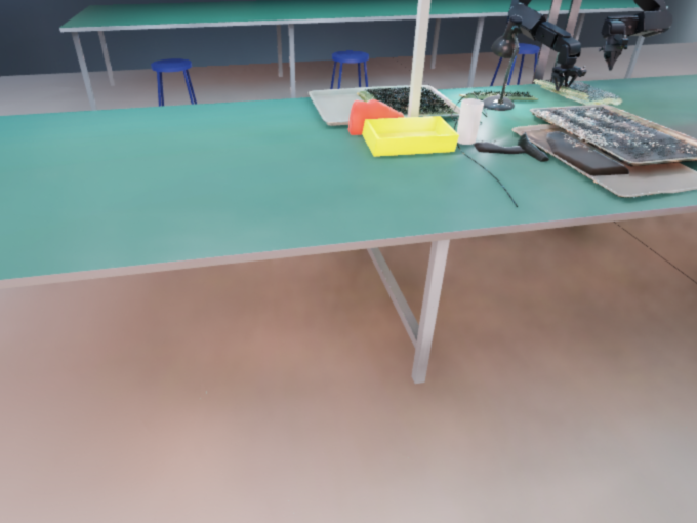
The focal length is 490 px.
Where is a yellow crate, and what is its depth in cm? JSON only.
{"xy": [401, 144], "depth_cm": 170.3}
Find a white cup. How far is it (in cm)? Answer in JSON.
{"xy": [469, 127], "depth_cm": 175.8}
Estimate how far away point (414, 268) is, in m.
2.411
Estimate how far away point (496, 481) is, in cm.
149.6
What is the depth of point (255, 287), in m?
2.286
